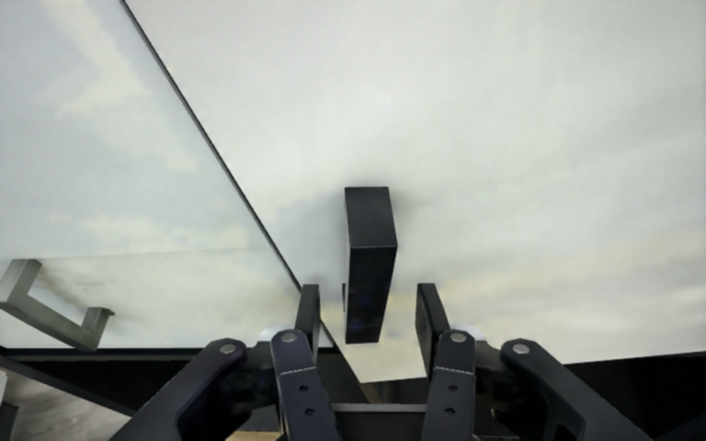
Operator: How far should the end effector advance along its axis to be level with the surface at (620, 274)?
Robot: approximately 0.037 metres
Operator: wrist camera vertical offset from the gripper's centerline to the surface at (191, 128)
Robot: up by 0.073 metres
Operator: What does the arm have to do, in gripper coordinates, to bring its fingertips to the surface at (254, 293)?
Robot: left by 0.074 metres, down by 0.054 metres, forward by 0.104 metres
